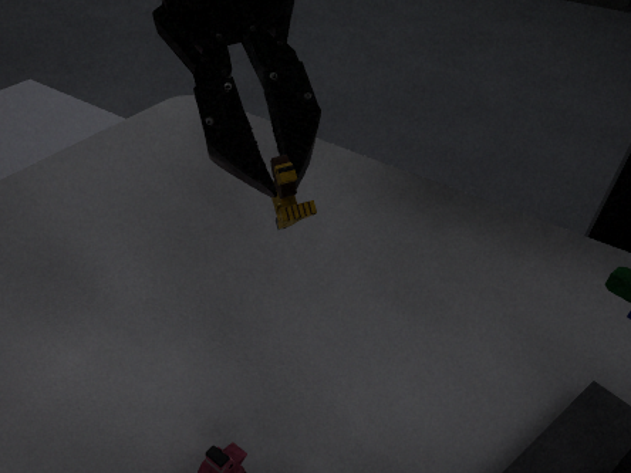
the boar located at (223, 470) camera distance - 28.3 centimeters.
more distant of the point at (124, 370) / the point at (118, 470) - The point at (124, 370).
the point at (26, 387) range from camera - 36.1 centimeters.
